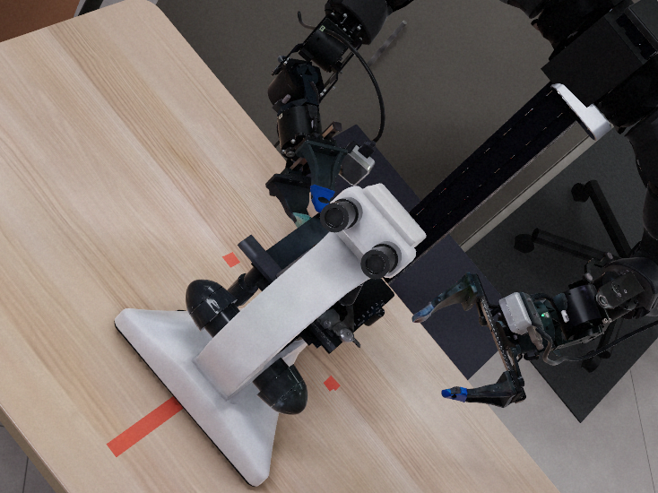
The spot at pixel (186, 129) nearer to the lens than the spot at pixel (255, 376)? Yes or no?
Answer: No.
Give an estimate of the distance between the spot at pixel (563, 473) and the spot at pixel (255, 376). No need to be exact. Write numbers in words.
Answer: One hundred fifty-four centimetres.
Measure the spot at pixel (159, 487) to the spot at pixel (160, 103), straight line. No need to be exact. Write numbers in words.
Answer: Fifty-eight centimetres.
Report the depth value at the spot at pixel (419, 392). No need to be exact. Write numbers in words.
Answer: One hundred fifty-six centimetres.
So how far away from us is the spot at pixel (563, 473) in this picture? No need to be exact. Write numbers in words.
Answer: Two hundred sixty-eight centimetres.
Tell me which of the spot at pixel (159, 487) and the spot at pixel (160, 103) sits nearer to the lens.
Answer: The spot at pixel (159, 487).
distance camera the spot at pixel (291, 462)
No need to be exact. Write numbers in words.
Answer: One hundred thirty-nine centimetres.
